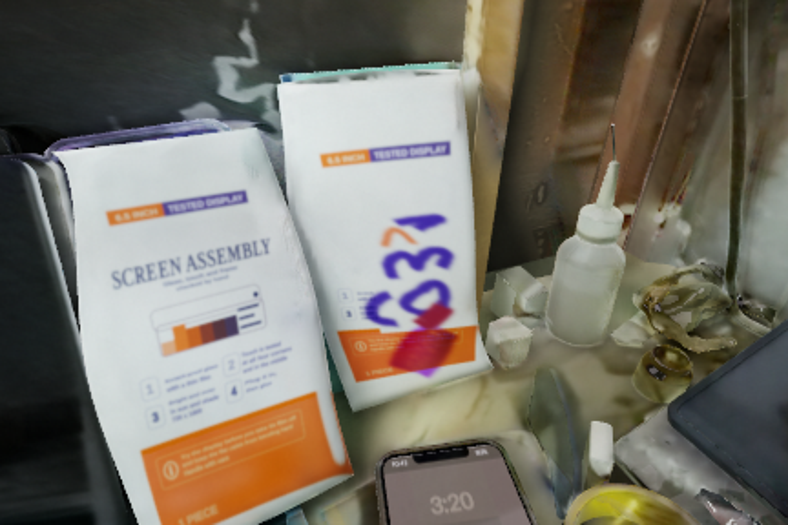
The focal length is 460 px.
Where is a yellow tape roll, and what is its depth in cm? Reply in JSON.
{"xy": [639, 511], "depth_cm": 19.6}
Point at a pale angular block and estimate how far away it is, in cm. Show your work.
Pixel: (528, 298)
Edge pixels: (494, 288), (545, 304)
Span in pixels = sqrt((545 - 494)**2 + (304 - 288)**2) = 53 px
Real span ~ 3.3 cm
Distance = focal length * real span / span in pixels = 460 * 3.3 / 53 = 28.6 cm
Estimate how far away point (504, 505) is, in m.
0.189
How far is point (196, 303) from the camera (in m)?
0.177
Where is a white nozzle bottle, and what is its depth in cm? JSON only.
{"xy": [595, 294], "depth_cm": 26.7}
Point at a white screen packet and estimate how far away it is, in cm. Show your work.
Pixel: (385, 345)
Edge pixels: (368, 71), (401, 397)
Span in pixels = sqrt((401 - 368)**2 + (397 - 71)**2) = 328 px
Real span ~ 16.4 cm
Distance = focal length * real span / span in pixels = 460 * 16.4 / 328 = 23.0 cm
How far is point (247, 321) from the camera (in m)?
0.184
